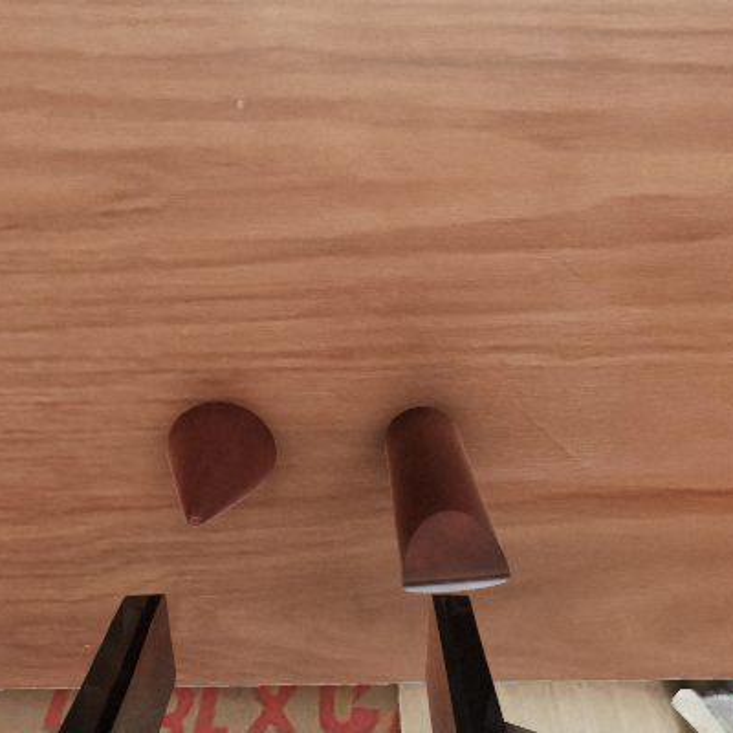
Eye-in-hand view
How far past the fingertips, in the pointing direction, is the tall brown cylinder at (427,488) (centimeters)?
5.3 centimeters
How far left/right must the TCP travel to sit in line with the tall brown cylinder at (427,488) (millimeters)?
32 millimeters right
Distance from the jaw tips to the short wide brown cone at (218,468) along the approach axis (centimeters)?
7.9 centimeters
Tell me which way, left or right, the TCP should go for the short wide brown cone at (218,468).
left
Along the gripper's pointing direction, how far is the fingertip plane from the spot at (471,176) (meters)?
0.106 meters
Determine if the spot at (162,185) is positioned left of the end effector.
yes
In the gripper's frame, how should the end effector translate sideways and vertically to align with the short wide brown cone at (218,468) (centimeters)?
3.2 centimeters left; 1.3 centimeters down
